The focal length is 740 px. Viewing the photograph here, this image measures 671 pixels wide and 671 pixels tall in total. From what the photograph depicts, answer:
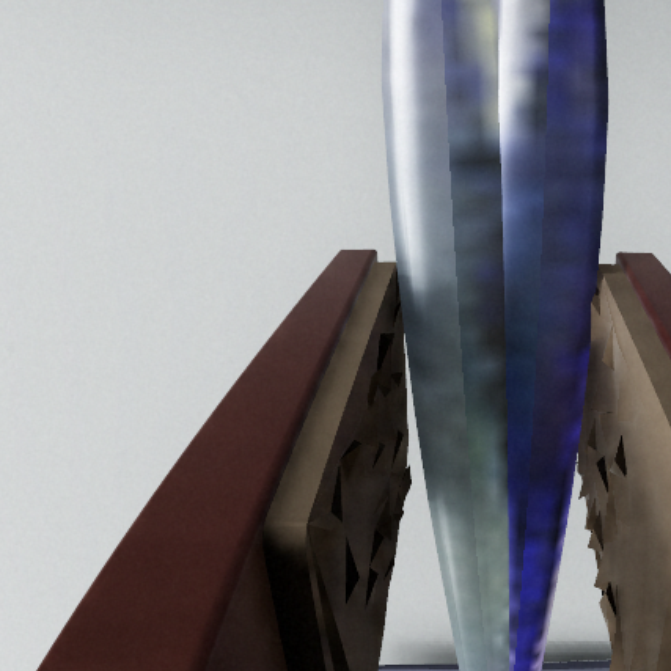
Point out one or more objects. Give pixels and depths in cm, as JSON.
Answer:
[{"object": "metal tweezers", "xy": [519, 58], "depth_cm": 5.2}]

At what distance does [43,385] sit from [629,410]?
140mm

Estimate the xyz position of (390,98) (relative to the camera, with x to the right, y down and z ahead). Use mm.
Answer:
(4, -19, 56)

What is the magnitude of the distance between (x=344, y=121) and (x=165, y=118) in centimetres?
3.3

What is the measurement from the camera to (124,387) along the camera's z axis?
0.152 meters

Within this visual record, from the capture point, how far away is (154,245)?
0.453 feet

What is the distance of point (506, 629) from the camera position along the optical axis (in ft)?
0.244

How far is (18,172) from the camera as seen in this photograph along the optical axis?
0.451ft

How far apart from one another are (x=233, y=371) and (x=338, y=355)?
101 millimetres

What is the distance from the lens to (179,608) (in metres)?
0.026

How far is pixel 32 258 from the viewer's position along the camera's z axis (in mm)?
144

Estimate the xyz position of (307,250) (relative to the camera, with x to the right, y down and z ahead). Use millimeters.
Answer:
(-5, -15, 133)

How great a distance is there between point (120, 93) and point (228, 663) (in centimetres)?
12.2

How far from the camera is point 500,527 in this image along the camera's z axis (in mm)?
68

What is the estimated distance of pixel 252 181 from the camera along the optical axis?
5.11 inches
